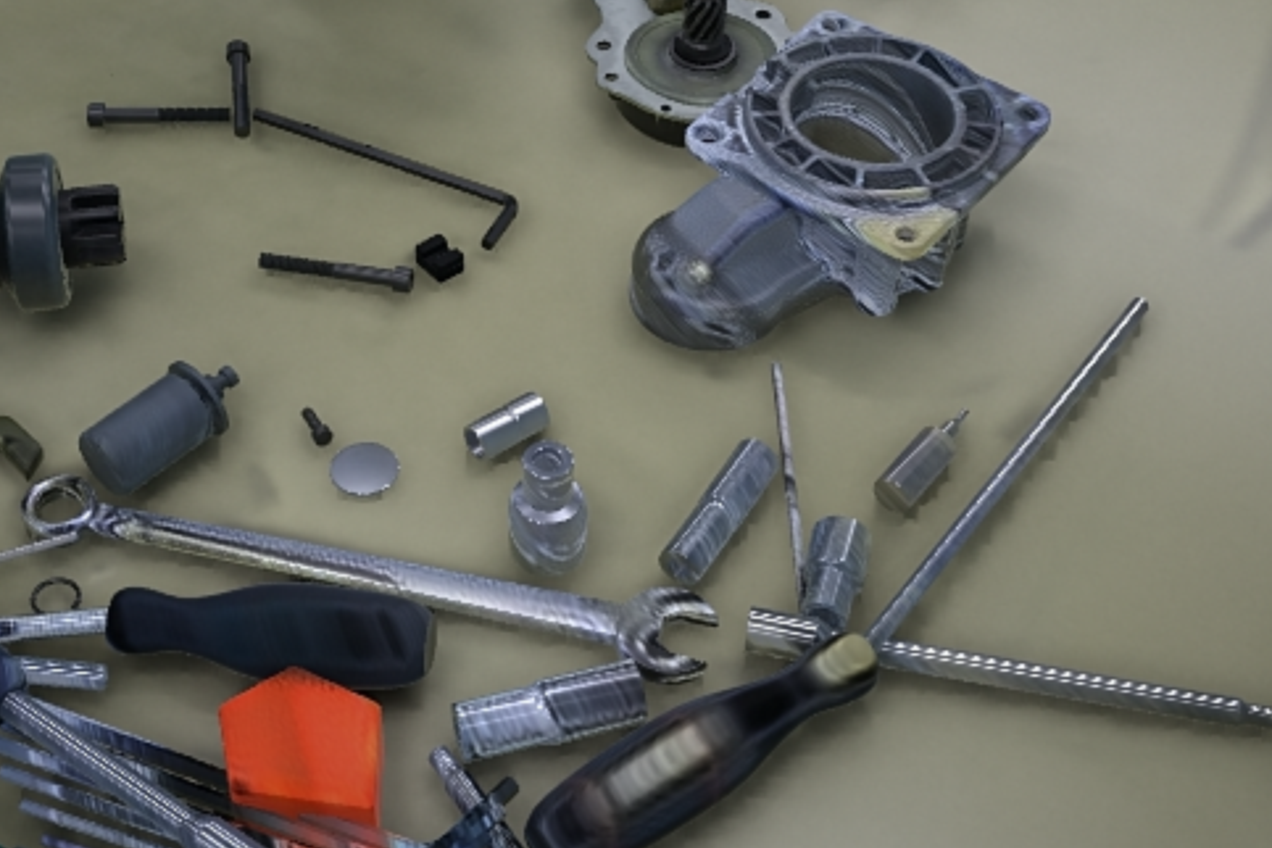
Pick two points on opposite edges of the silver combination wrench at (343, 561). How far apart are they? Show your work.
Actual span ≈ 19.1 cm
Edges: (27, 489), (660, 634)
Span in the image = √((660 - 27)² + (634 - 489)²) = 649 px
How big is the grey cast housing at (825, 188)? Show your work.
Actual span ≈ 12.7 cm
Edges: (713, 352), (925, 45)
Span in the image = √((925 - 713)² + (352 - 45)²) = 373 px
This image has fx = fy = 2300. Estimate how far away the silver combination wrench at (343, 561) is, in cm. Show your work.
Distance from the camera = focal length × actual span / span in the image = 2300 × 19.1 / 649 = 67.7 cm
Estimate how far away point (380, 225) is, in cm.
77.0
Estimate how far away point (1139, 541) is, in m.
0.670
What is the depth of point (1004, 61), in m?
0.841
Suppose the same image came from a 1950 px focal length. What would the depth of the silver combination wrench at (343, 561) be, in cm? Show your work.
Distance from the camera = focal length × actual span / span in the image = 1950 × 19.1 / 649 = 57.4 cm
